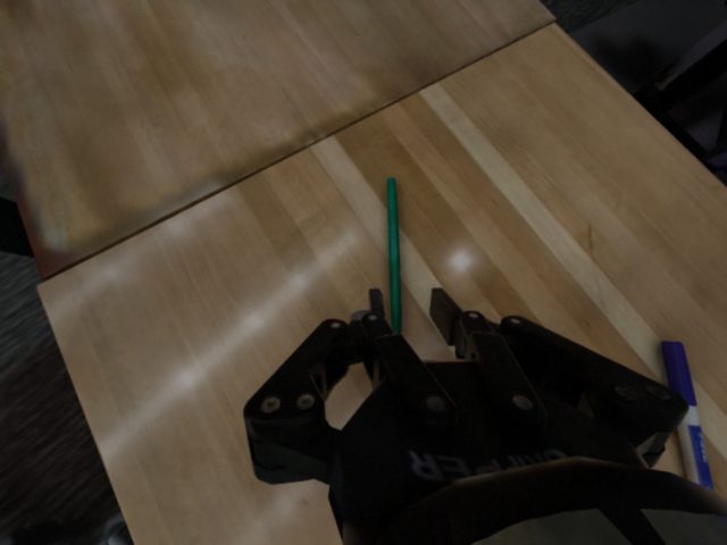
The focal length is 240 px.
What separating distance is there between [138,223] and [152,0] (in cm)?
26.9

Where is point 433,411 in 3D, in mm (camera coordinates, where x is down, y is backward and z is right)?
(37, -65, 19)

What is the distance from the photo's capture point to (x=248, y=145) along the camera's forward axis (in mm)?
233

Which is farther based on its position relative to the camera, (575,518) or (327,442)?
(327,442)

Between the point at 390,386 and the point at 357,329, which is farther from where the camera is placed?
the point at 357,329

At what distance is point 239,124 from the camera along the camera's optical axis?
23.8 centimetres

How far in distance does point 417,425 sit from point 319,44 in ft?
1.175

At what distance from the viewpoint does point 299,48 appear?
26.2 cm

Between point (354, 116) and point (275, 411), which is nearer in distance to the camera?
point (275, 411)

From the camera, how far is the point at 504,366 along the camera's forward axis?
8.1 centimetres

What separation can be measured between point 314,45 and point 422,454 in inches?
14.32

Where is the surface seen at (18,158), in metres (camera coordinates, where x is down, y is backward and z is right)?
(-0.104, -0.220, -0.315)

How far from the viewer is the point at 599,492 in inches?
1.23

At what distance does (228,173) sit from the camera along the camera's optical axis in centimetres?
22.5

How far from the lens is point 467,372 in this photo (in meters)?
0.087

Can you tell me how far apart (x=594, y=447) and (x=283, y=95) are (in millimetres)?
325

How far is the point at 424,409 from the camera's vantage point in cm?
6.5
